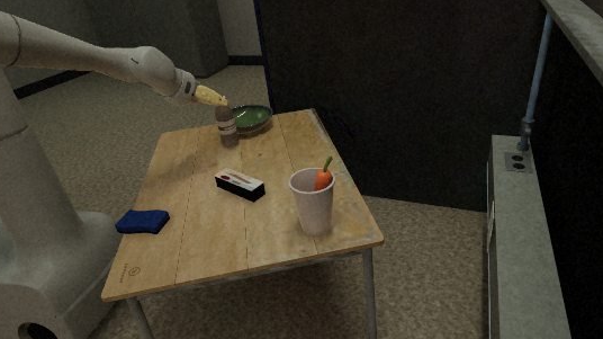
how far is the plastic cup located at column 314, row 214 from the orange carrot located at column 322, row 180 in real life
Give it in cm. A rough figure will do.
Around 8 cm.
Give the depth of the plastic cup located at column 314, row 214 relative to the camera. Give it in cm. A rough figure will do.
81 cm.
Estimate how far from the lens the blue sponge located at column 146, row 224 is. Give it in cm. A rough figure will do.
The depth is 92 cm.
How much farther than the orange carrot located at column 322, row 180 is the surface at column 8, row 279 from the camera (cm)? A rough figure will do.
Approximately 27 cm.
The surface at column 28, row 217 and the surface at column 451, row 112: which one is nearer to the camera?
the surface at column 28, row 217
